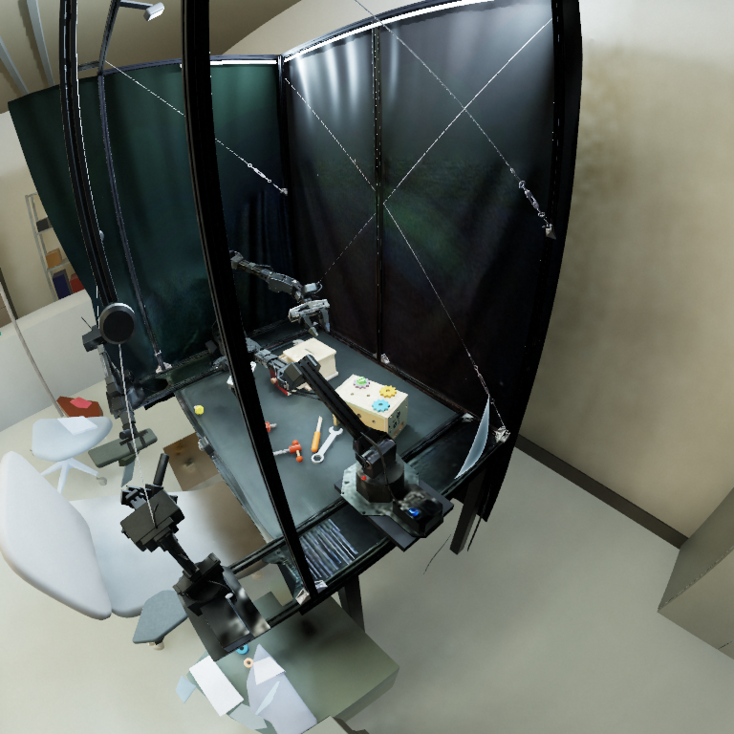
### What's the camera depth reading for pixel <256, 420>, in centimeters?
41.7 centimetres.

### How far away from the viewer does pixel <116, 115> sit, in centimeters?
90.3 centimetres.

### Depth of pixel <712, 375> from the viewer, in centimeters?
104.8 centimetres.

